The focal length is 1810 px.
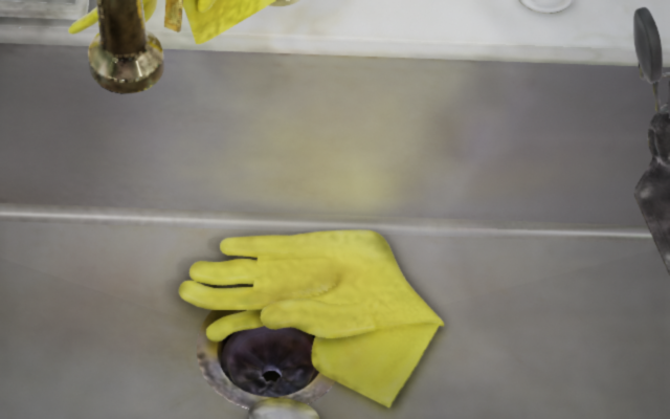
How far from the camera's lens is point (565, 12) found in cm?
139.1

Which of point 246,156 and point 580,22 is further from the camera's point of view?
point 246,156

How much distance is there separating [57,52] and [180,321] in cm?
25.4

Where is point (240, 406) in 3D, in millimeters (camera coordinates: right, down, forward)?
(-76, 159, 1454)

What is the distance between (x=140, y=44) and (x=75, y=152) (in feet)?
1.044

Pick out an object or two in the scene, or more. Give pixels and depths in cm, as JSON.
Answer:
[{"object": "brass faucet", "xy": [127, 42], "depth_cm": 117.0}, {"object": "yellow glove", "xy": [307, 295], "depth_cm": 149.4}]

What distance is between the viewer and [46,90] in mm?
1423

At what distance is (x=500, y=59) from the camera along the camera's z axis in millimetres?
1382

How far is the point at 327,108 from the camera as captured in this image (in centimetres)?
143.4

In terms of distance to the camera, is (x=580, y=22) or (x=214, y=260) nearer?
(x=580, y=22)

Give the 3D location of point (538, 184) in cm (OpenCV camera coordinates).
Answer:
(16.9, -2.0, 150.2)

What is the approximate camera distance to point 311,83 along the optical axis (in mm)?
1412

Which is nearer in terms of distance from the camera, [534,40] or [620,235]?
[534,40]

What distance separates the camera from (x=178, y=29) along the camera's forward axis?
1.180 metres

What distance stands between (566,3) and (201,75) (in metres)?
0.288

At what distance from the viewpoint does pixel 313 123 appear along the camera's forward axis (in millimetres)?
1447

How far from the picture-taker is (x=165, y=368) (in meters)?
1.471

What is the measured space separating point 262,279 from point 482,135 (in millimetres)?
217
